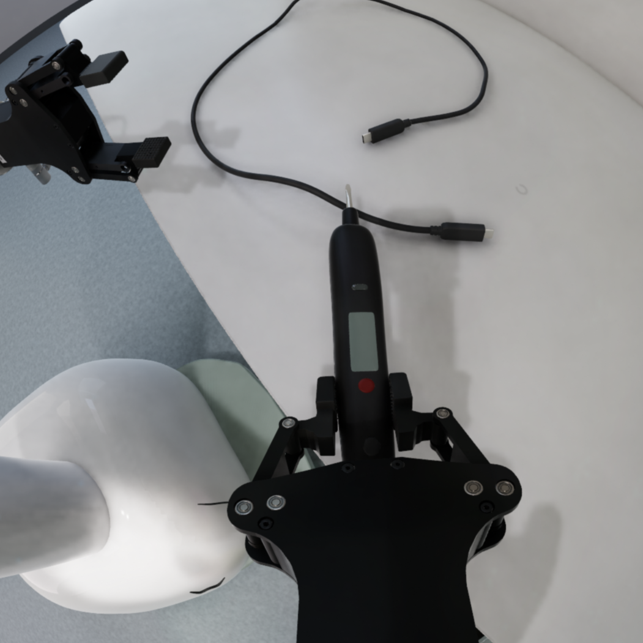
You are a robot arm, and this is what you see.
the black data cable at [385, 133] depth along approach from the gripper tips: 17.7 cm.
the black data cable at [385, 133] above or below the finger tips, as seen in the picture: Above.
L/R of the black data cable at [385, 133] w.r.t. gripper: Right.
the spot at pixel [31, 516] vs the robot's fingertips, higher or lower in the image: Lower.
